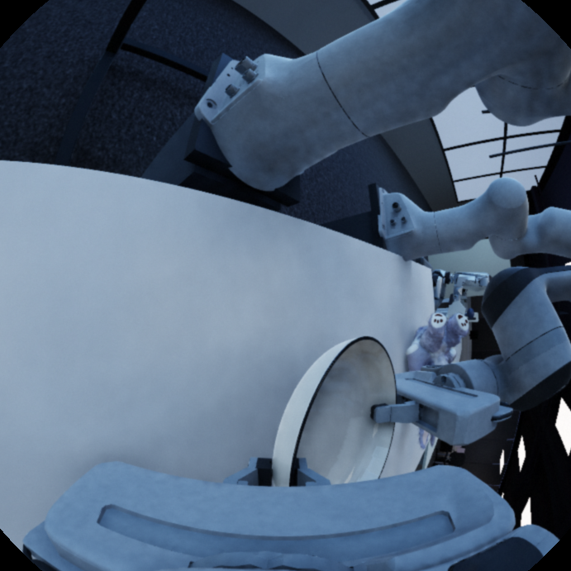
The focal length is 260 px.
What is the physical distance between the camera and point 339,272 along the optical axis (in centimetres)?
35.1

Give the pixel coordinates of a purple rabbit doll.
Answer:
(430, 348)

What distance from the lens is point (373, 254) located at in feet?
1.498

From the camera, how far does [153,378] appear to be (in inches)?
5.97

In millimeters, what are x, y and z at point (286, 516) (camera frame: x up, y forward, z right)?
(-95, 75, 0)

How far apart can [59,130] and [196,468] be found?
1112 millimetres

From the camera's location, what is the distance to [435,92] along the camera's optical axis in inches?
5.52

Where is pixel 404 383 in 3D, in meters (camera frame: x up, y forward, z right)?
(-0.130, 0.302, 0.160)

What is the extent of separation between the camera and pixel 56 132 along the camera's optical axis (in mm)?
546

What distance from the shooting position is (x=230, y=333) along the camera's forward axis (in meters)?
0.207

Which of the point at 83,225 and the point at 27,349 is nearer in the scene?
the point at 27,349

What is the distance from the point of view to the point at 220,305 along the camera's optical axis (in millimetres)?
202

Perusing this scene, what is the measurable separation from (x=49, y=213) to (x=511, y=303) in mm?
440

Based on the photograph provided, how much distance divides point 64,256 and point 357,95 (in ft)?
0.808

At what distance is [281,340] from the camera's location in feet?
0.823

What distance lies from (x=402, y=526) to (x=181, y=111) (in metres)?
1.406

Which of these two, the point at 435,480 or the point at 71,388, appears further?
the point at 71,388

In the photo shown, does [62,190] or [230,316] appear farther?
[230,316]
